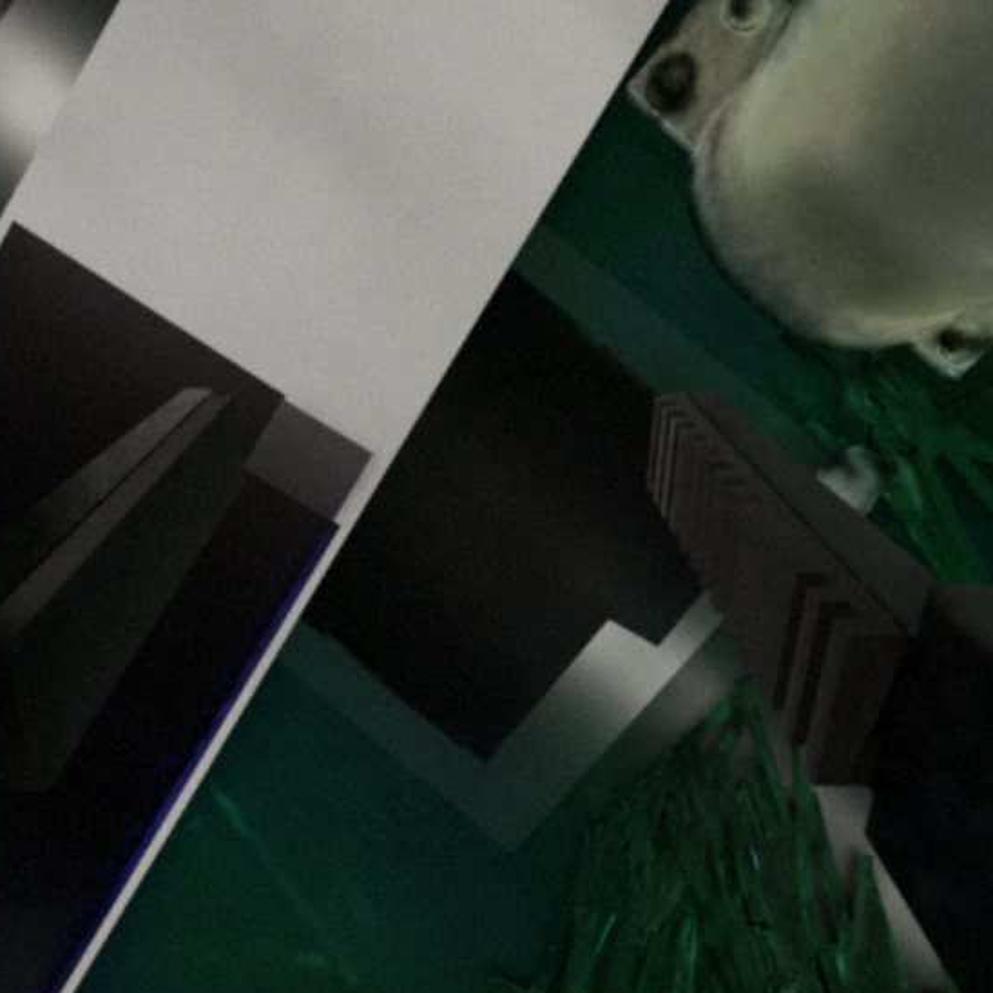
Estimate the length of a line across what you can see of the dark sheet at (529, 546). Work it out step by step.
Real span ≈ 12.1 cm
Opposite edges: (376, 740), (692, 341)
Apparent span = √((692 - 376)² + (740 - 341)²) = 509 px
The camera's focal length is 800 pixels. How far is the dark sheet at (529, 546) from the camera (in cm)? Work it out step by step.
Depth = focal length × real span / apparent span = 800 × 12.1 / 509 = 19.0 cm
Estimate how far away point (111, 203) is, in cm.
18.8
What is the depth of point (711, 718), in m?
0.191
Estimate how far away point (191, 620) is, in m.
0.193
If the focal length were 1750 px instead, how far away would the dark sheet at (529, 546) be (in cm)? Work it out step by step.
Depth = focal length × real span / apparent span = 1750 × 12.1 / 509 = 41.6 cm
